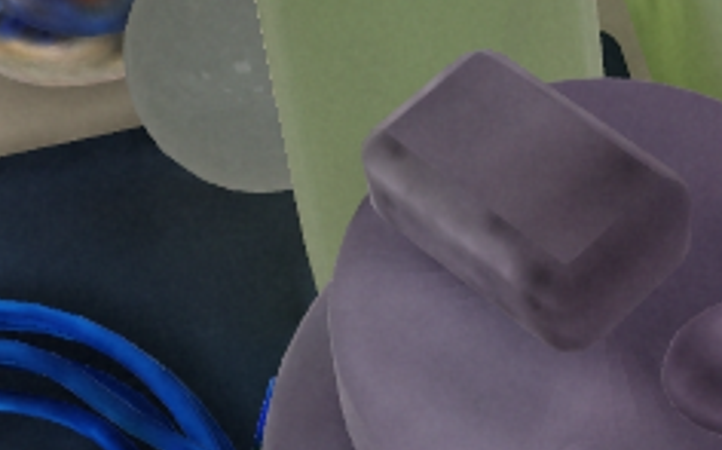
What's the z-distance of the white ceramic ornament at x=96, y=56 from the camera? In inches, please. Answer: 22.3 inches.
depth from camera for pixel x=282, y=270
In inches, please. Answer: 20.6 inches.
Is pixel x=555, y=381 more distant from the camera than 6 inches? Return a boolean. Answer: True
How far off is pixel x=686, y=408 from whoever took this picture? In inches, please. Answer: 9.5 inches.
Pixel x=136, y=417 — depth? In inches, please. Answer: 19.1 inches.
Distance from camera to pixel x=570, y=246: does it exceed 21 inches? Return a boolean. Answer: False
Tell me the distance from the viewpoint to pixel x=692, y=176. In inches, please. Answer: 10.5 inches.
At what distance from the camera does pixel x=640, y=246 appear? In inches, please. Answer: 9.5 inches.
